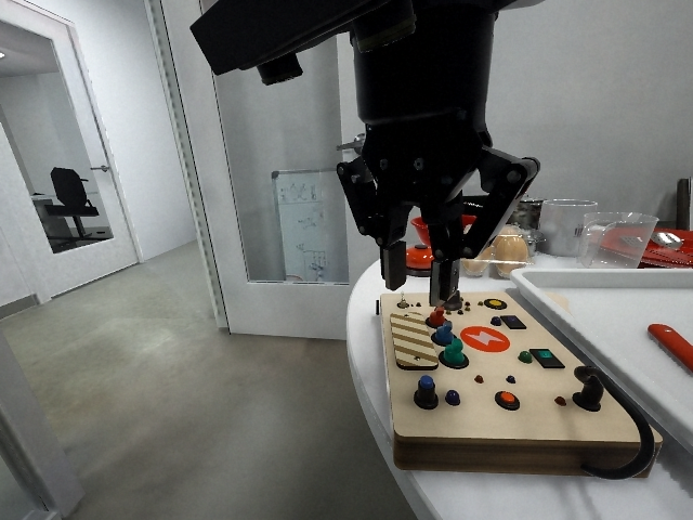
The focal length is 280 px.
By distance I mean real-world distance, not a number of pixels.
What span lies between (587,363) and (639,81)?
1.658m

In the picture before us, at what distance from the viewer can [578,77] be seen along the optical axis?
1227 mm

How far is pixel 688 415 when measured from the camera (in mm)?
166

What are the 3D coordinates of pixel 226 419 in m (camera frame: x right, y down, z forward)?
(-0.465, 0.621, 1.091)

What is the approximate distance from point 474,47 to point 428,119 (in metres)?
0.036

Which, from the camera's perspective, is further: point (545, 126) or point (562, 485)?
point (545, 126)

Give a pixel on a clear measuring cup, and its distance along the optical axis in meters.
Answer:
(607, 232), 0.411 meters

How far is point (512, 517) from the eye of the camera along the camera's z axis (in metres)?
0.149

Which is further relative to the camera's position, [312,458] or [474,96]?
[312,458]

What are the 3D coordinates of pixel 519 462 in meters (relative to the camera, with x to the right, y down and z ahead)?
(0.102, 0.119, 0.165)

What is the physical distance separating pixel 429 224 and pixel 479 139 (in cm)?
5.4

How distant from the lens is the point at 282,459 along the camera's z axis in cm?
92.9

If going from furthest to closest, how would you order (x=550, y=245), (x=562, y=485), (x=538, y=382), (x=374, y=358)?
(x=550, y=245) → (x=374, y=358) → (x=538, y=382) → (x=562, y=485)

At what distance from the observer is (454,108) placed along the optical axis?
144 millimetres

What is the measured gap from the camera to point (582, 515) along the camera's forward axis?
0.148 m

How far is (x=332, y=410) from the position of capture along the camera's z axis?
43.69 inches

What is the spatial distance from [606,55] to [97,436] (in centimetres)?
255.0

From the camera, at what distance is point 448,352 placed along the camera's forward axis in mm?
220
